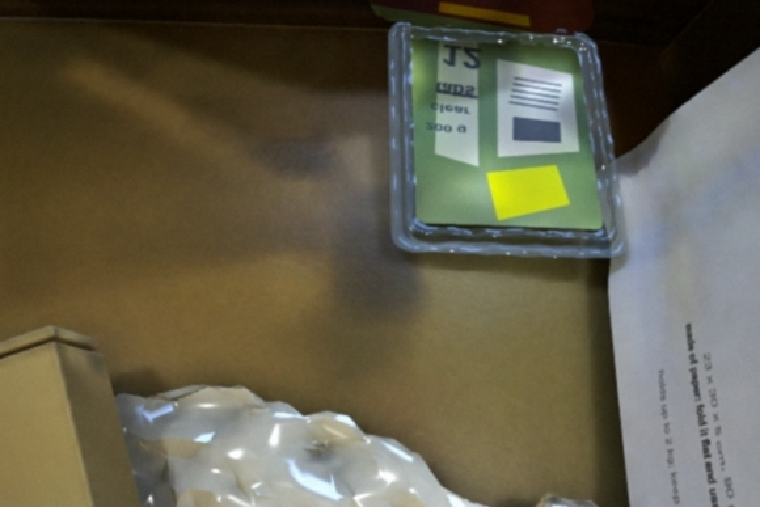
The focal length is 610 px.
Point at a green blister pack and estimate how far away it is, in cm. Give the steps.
Location: (464, 148)
Opposite edges: (389, 119), (605, 100)
Size in the image = sqrt((605 - 389)**2 + (119 - 100)**2) = 217 px
True size ~ 8.6 cm
Distance = focal length * true size / size in the image = 610 * 8.6 / 217 = 24.2 cm
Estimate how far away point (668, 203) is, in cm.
21.9
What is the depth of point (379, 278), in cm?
22.2
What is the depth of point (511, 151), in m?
0.231
